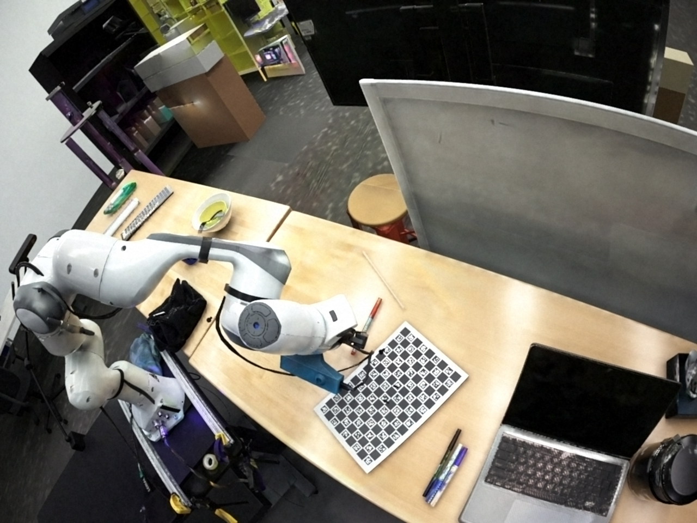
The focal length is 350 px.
1. Is it more than 2200 mm from the camera to the point at x=216, y=209? Yes or no?
no
2. Which of these is closer to the viewer: the point at x=452, y=126 or the black cloth at x=169, y=320?
the point at x=452, y=126
3. i need the depth for the point at x=57, y=284
446 mm
4. If I'm looking through this camera, how far away is the point at x=513, y=336?
715 mm
5. I want to know how far the point at x=390, y=205 is from the camera.
1364 mm
6. Need depth of the point at x=393, y=428 from the camera.
692 mm
